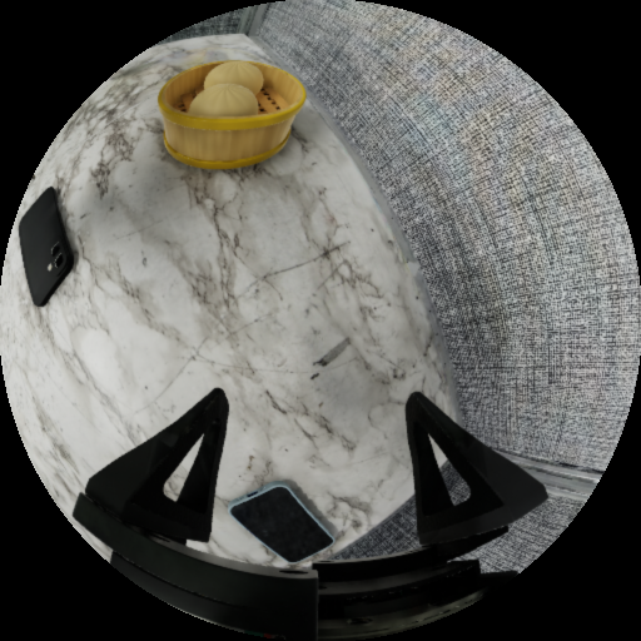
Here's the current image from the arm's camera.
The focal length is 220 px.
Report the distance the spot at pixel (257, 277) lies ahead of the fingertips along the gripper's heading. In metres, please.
0.123m
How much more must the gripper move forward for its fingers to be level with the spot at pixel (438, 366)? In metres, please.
0.142m
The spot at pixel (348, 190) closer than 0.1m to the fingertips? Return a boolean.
False
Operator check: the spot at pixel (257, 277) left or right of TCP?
Left
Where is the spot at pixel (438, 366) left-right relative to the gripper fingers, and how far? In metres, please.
Right by 0.170m
